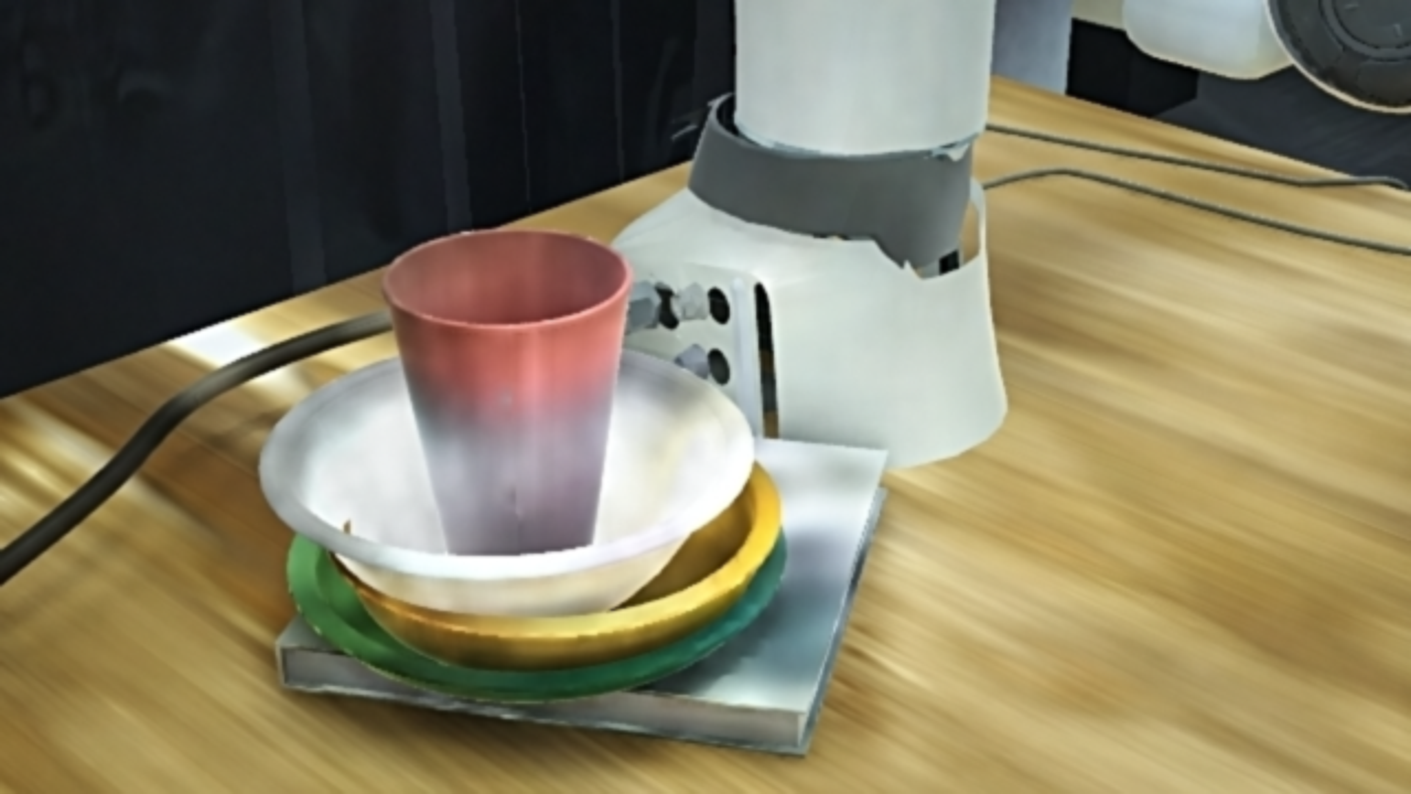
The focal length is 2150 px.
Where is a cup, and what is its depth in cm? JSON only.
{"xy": [503, 444], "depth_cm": 74.5}
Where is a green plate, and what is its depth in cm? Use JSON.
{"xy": [351, 625], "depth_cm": 79.7}
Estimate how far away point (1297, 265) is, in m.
1.160
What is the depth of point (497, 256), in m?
0.795
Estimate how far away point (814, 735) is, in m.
0.776
